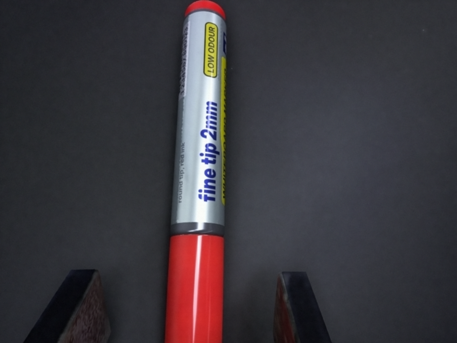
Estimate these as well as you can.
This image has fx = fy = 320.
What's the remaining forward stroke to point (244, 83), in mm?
Roughly 74 millimeters
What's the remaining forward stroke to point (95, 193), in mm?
Roughly 42 millimeters
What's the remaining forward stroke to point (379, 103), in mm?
Roughly 68 millimeters
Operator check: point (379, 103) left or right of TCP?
Right
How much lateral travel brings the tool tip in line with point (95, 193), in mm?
Left by 41 millimeters
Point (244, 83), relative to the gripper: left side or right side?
Right
